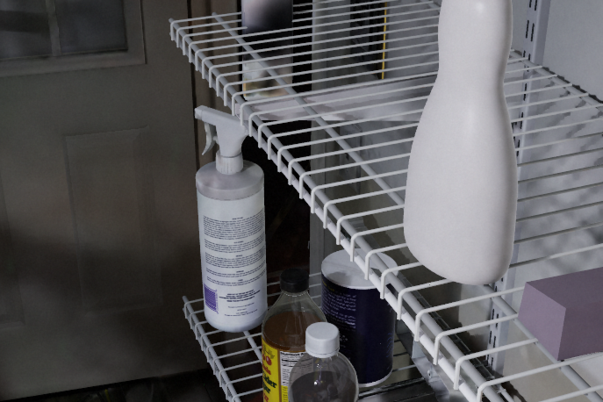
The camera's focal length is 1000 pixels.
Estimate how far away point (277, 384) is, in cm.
104.1
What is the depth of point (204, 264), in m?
1.22
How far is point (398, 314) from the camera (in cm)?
65.1
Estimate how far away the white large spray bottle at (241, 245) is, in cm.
123.1
